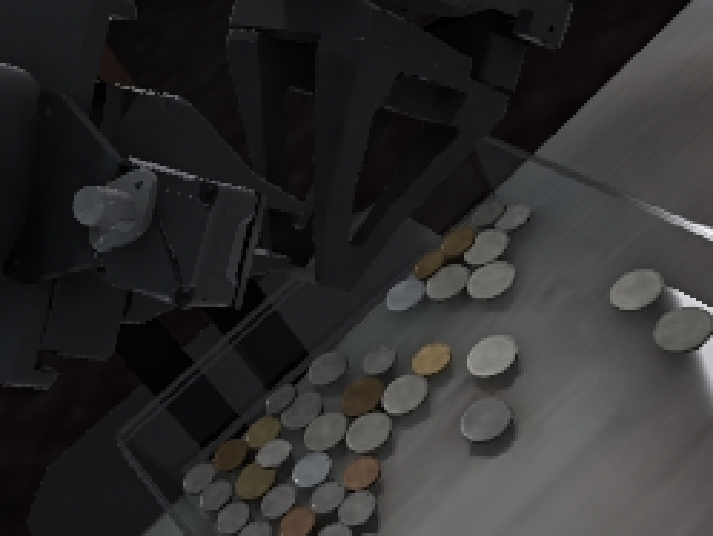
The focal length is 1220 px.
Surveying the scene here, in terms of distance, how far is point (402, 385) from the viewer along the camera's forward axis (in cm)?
59.3

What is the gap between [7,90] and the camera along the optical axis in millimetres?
298

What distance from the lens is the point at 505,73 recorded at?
1.298 feet

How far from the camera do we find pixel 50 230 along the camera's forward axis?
11.30 inches

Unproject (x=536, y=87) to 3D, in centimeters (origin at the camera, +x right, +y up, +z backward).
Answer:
(28.2, 28.5, -204.2)

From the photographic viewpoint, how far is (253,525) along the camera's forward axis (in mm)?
571

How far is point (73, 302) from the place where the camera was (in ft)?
1.001

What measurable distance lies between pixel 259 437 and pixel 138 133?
1.074 feet

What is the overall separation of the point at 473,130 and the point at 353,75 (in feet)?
0.180

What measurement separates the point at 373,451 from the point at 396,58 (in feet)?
0.829

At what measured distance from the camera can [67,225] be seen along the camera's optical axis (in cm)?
28.1

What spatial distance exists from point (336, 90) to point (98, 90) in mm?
75

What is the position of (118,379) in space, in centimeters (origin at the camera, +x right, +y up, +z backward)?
(-40.3, -18.9, -202.2)

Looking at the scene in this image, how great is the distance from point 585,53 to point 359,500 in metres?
1.597

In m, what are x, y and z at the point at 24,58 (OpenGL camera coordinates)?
(-0.087, 0.055, -0.316)

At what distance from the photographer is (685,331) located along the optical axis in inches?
21.19

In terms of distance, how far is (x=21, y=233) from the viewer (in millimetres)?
298
